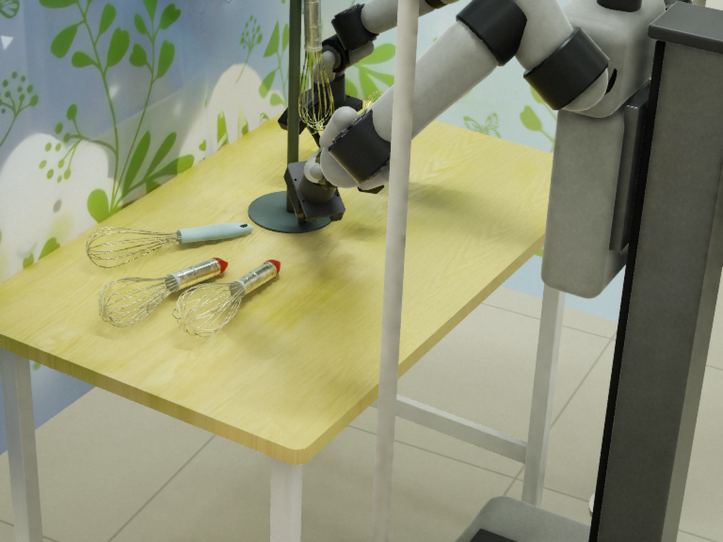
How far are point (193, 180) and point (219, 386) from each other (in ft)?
2.03

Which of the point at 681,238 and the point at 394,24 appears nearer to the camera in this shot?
the point at 681,238

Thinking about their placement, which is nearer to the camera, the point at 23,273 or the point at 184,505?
the point at 23,273

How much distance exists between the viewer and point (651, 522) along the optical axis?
2.47m

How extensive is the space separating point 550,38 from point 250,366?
0.62m

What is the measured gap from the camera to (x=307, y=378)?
2256 mm

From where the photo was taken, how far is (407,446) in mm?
3384

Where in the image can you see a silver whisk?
(189, 273)

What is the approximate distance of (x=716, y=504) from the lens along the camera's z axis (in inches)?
128.07

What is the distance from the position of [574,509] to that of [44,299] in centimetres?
127.1

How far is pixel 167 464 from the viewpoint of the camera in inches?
129.97

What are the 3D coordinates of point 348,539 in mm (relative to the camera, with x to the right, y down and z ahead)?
(-24, 508, 3118)

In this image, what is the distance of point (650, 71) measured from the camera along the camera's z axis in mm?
2255

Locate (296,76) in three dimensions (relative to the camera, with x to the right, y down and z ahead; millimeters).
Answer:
(-101, -301, 2552)

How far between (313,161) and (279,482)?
518 mm

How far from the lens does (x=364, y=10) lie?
261.2 cm

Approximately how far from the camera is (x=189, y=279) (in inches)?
95.59

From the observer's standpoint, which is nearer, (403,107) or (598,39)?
(403,107)
